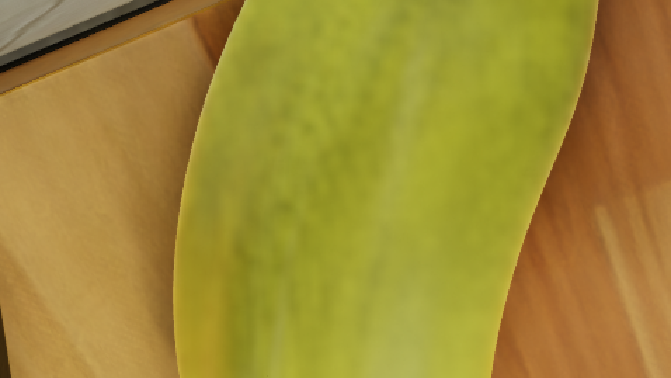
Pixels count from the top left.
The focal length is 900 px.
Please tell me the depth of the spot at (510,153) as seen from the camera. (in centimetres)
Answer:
The camera is 6.5 centimetres from the spot at (510,153).
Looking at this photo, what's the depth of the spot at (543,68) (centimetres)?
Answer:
Depth: 6.4 centimetres.
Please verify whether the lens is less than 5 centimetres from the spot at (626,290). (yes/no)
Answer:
No
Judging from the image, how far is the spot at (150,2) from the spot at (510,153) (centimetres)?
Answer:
About 5.1 centimetres apart.
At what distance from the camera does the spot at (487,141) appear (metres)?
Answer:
Roughly 0.064 metres.
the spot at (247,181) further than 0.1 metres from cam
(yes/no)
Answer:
No
